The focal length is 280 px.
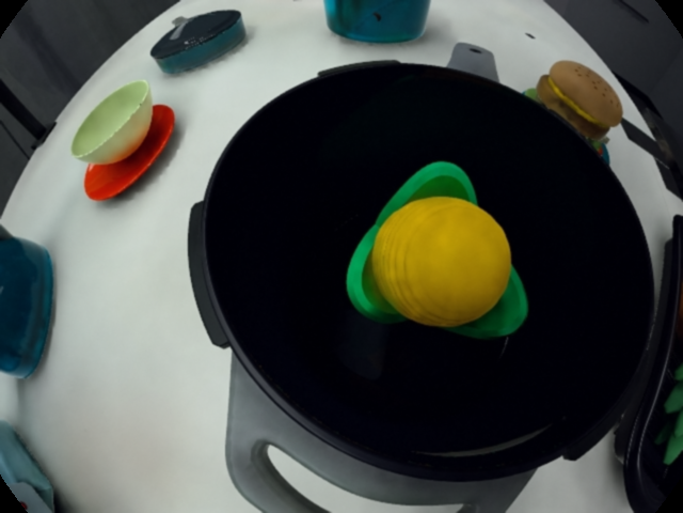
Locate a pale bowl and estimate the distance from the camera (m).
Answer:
[93,139], 0.156 m

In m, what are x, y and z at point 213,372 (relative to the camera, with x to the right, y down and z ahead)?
(-0.063, 0.057, 0.120)

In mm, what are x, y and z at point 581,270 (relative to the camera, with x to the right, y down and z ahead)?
(81, 5, 70)

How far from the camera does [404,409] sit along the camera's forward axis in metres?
0.09

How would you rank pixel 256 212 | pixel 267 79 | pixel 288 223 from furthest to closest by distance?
1. pixel 267 79
2. pixel 288 223
3. pixel 256 212

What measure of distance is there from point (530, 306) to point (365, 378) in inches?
3.02

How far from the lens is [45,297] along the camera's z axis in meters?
0.12

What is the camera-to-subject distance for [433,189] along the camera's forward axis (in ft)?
0.25

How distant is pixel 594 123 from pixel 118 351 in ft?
1.11

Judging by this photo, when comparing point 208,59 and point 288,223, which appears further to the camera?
point 208,59

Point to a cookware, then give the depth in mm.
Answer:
(220,19), 202 mm

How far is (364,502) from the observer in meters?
0.10

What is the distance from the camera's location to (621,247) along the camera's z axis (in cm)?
5.1

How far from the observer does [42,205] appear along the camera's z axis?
0.17 m

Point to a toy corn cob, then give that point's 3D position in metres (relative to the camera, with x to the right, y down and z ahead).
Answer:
[469,282], at (0.024, 0.005, 0.050)

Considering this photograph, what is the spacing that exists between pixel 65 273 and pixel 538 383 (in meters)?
0.29

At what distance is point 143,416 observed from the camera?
0.11 m

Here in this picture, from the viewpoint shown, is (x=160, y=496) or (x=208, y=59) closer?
(x=160, y=496)

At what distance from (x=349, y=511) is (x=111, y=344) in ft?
0.53

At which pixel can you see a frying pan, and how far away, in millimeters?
(200, 52), 204 millimeters

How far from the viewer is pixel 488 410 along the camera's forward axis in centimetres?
6.9
